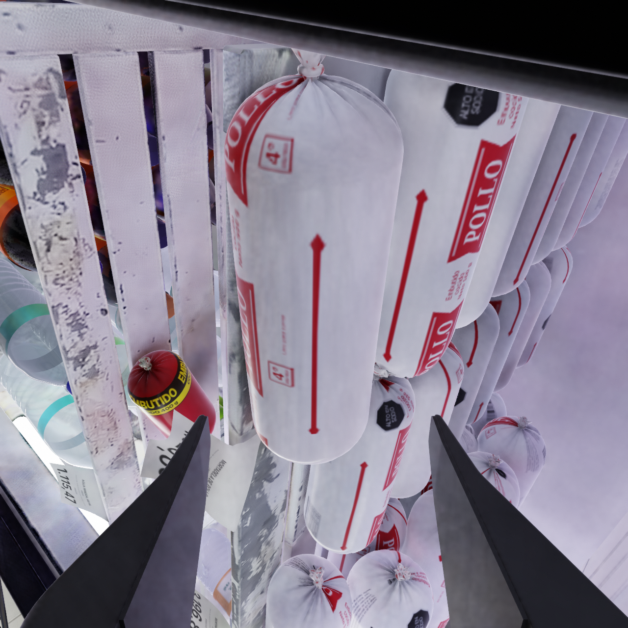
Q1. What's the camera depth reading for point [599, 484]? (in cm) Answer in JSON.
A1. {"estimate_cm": 68.3}

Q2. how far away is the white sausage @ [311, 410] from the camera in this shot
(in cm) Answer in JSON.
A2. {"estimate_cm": 21.2}

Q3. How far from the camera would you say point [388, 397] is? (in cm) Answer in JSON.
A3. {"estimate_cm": 29.0}

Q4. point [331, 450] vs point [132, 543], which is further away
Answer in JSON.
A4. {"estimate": "point [331, 450]"}

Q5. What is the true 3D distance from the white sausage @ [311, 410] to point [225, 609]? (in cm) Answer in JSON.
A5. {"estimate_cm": 64.0}

